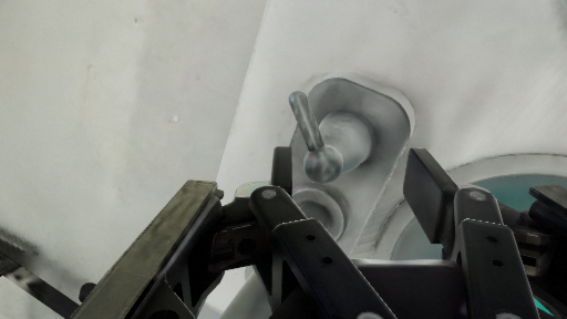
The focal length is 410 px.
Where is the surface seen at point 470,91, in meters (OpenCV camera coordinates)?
(0.091, -0.033, 0.199)

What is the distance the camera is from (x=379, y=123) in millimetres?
204

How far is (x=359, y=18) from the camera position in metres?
0.206

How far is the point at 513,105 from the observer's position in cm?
19.5

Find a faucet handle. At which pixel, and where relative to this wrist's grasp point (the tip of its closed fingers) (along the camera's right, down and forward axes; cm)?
[332,157], offset (-0.7, -0.3, -0.6)

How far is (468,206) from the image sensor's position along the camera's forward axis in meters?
0.119

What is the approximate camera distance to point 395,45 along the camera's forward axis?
0.205 metres

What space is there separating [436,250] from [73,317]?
258mm

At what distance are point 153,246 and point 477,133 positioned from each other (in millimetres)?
172

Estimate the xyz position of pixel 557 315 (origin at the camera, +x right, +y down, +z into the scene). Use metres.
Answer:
(0.079, 0.045, 0.118)

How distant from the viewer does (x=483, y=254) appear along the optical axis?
0.093 metres

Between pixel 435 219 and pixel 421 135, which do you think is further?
pixel 421 135

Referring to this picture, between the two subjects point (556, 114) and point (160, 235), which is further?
point (556, 114)

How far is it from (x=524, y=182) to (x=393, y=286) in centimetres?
19.6

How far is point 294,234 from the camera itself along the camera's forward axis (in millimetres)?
98

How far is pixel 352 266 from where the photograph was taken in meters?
0.088

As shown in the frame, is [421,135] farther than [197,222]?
Yes

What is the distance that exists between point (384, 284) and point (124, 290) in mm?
56
